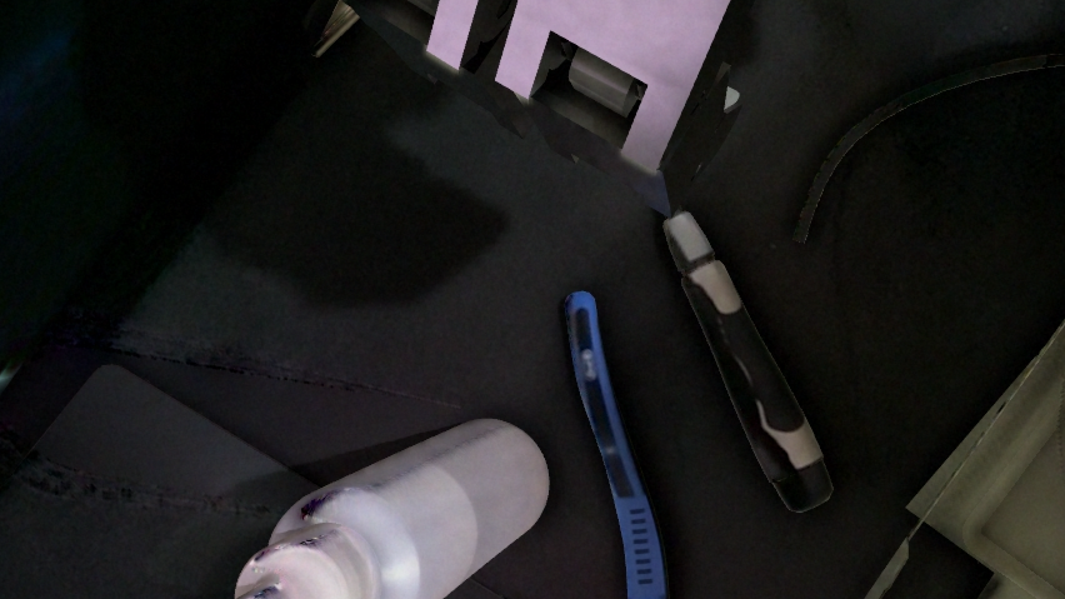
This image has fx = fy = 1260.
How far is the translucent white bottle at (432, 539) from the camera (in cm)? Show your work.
True span ≈ 4.6 cm
Endpoints: (379, 461), (461, 582)
Span in pixels = √((461 - 379)² + (582 - 461)²) = 146 px
Depth = focal length × true span / span in pixels = 1260 × 4.6 / 146 = 39.7 cm
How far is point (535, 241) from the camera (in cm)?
49.0
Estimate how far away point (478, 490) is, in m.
0.410
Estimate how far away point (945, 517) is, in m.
0.442
